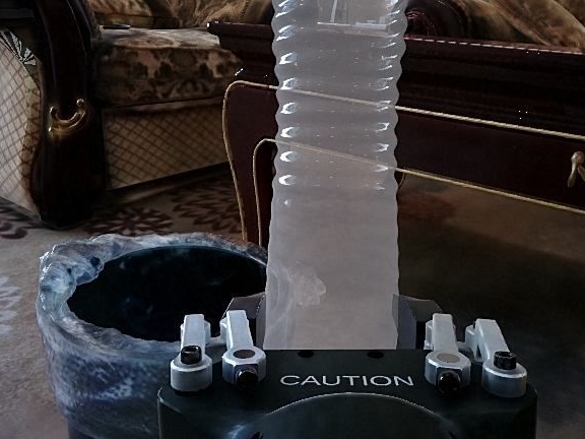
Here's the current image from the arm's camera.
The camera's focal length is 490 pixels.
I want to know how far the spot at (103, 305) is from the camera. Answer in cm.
55.6 centimetres
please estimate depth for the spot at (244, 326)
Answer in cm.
14.4 centimetres
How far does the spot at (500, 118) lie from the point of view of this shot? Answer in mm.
672 millimetres
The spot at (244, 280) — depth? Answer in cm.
59.1 centimetres
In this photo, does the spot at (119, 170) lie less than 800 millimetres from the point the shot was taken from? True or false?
false
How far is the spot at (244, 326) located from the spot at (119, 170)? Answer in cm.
125.8 centimetres
